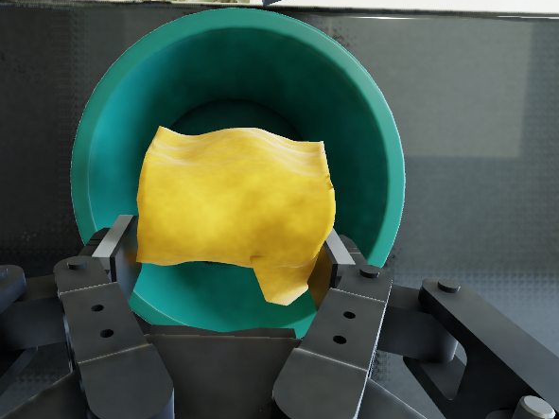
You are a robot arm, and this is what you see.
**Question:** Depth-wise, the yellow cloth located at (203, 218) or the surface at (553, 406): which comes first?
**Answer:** The surface at (553, 406) is closest.

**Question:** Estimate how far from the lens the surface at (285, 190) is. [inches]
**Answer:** Roughly 5.3 inches from the viewpoint.

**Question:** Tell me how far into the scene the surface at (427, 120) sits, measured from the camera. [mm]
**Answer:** Estimated at 323 millimeters.

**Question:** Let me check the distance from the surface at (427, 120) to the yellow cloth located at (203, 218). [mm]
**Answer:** About 247 millimeters apart.

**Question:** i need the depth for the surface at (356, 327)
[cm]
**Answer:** It's roughly 8.1 centimeters from the lens.

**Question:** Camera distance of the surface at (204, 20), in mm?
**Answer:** About 196 millimeters.

